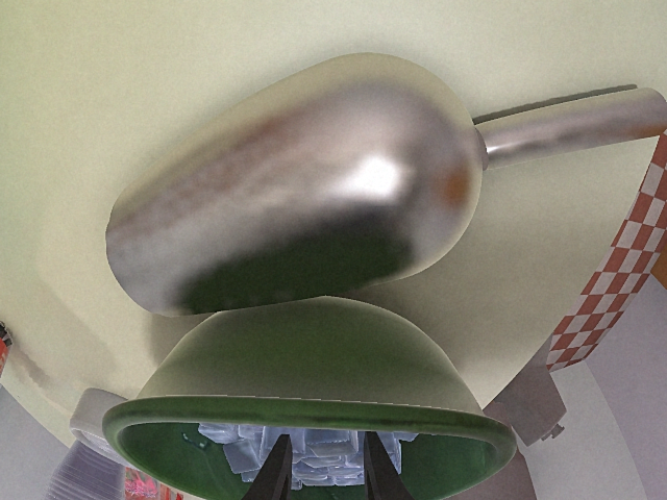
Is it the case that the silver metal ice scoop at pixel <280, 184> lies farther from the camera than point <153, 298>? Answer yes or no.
No
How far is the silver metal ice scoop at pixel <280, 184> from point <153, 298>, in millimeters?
Measured point to point, the silver metal ice scoop at pixel <280, 184> and point <153, 298> are 60 mm apart.
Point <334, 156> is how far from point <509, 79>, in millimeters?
The actual distance between point <509, 79> and point <334, 156> is close to 67 mm.
